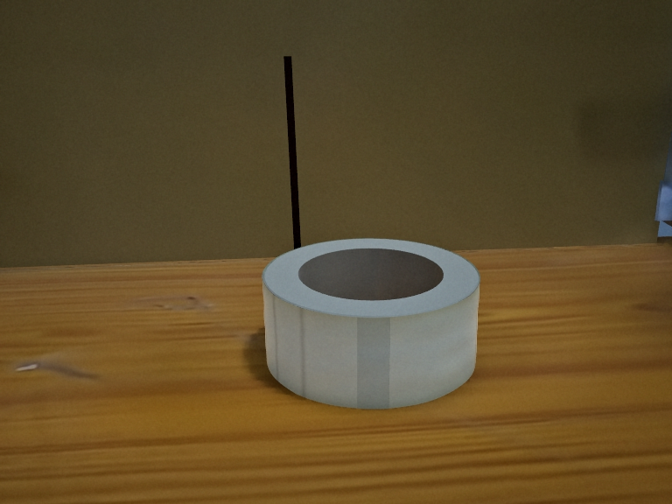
Estimate the distance between the camera and the white tape roll. A rough figure will do. Answer: 32cm.
What's the grasp width for the white tape roll? A rough figure will do. Answer: 11cm.
